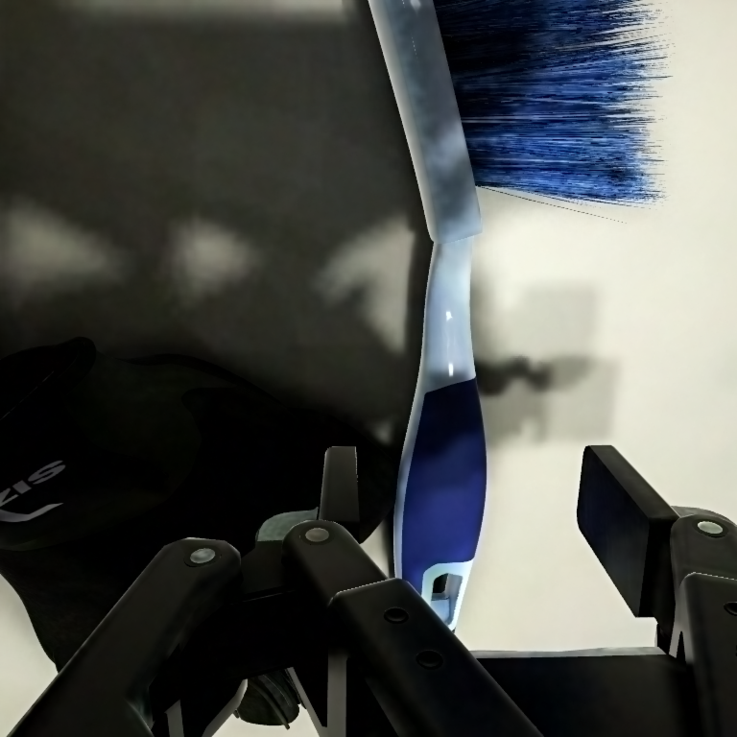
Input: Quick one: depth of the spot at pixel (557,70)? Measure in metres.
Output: 0.17 metres
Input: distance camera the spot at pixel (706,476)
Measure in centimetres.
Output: 25 centimetres
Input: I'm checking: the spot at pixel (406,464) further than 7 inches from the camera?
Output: yes
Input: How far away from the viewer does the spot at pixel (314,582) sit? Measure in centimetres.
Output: 11 centimetres
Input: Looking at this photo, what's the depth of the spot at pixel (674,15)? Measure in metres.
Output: 0.20 metres
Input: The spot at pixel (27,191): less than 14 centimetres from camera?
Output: no
